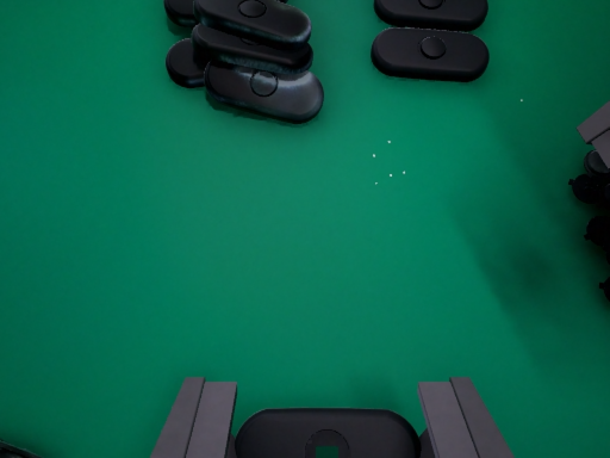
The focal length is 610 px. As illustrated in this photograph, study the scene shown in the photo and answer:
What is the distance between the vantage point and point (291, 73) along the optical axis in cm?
22.1

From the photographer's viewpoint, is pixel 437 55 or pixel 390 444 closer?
pixel 390 444

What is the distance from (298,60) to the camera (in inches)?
8.65

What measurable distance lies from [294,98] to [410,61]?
0.047 m

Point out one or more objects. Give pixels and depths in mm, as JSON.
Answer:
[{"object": "black oval cover", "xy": [462, 61], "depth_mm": 232}]

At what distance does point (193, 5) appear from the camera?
225mm

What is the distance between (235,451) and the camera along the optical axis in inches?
5.72

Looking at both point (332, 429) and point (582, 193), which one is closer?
point (332, 429)

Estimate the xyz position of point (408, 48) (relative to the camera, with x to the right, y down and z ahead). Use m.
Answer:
(0.039, -0.069, 0.234)

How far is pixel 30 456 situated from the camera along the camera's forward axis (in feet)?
0.565

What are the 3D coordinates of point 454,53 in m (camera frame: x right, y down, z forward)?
(0.057, -0.067, 0.233)

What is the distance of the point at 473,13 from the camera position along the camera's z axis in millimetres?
240

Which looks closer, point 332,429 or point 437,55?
point 332,429

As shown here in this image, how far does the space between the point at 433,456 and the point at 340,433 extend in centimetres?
2.2

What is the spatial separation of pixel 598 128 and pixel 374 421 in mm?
86

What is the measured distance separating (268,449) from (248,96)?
12.9 centimetres

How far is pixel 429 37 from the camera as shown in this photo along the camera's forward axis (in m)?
0.234

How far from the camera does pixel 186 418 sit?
12.9 cm
